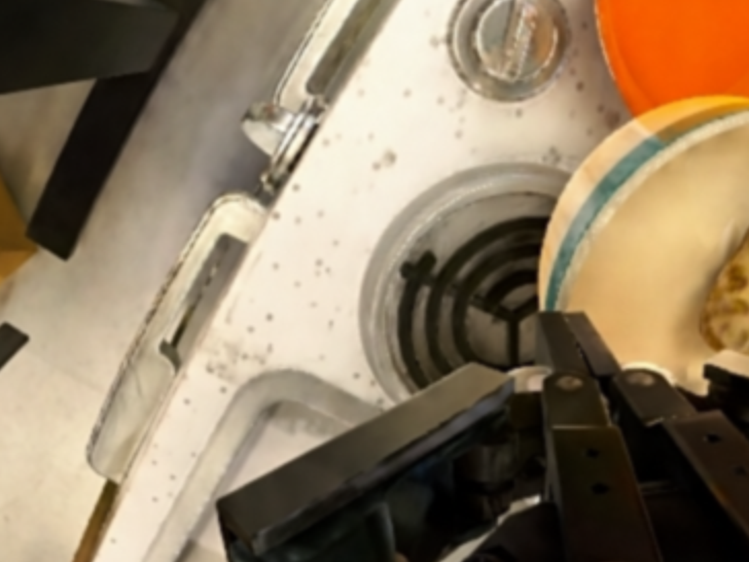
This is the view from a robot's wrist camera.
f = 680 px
Question: What's the remaining forward stroke to the stove knob seen at <509, 29>, in mm? Answer in JSON.
Answer: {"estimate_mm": 116}

Question: In the tool frame, where vertically is the stove knob seen at <509, 29> compared with the gripper's line of pointing, in mm? Answer in JSON. Count up as positive.
Answer: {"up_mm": 79}

